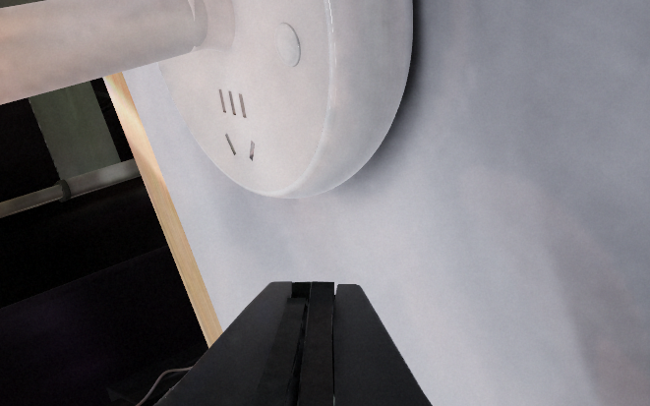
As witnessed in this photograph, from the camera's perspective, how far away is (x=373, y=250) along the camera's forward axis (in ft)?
0.765

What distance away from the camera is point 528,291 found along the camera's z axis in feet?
0.587

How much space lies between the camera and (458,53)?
17.2 cm

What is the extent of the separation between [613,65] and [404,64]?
0.054 metres

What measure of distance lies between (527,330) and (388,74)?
0.251 ft

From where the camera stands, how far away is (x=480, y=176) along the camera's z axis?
0.180 metres

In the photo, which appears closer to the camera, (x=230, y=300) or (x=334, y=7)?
(x=334, y=7)

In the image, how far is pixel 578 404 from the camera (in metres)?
0.177

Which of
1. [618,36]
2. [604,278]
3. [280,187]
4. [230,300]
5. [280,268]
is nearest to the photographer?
[618,36]

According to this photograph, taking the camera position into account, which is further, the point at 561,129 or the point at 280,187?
the point at 280,187

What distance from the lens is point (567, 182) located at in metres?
0.157

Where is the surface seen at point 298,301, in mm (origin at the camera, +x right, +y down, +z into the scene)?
(-3, 10, 71)

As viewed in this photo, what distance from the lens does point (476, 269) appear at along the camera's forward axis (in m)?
0.193

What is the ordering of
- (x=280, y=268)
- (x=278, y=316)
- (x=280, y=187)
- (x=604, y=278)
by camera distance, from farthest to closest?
(x=280, y=268) → (x=280, y=187) → (x=604, y=278) → (x=278, y=316)

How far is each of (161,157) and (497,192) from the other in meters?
0.231

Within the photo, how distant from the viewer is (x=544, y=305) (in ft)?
0.577

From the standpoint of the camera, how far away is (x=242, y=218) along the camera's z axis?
12.25 inches

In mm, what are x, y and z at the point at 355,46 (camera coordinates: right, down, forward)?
(7, -36, 164)

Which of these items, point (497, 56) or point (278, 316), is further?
point (497, 56)

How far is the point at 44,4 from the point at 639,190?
0.144 metres

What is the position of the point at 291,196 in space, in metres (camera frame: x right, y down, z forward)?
(-0.010, -0.002, 0.209)

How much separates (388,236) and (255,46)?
0.240 ft

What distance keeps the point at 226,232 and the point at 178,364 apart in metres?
1.712
